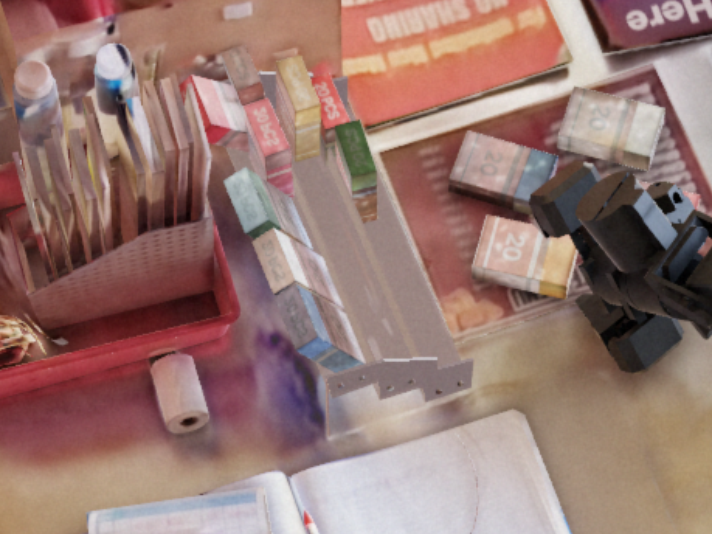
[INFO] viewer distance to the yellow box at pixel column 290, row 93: 2.9 metres
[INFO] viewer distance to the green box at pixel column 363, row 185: 2.9 metres
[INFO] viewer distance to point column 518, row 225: 3.0 metres
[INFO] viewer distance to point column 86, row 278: 2.9 metres
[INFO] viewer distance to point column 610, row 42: 3.1 metres
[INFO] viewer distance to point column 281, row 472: 2.8 metres
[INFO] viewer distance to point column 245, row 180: 2.8 metres
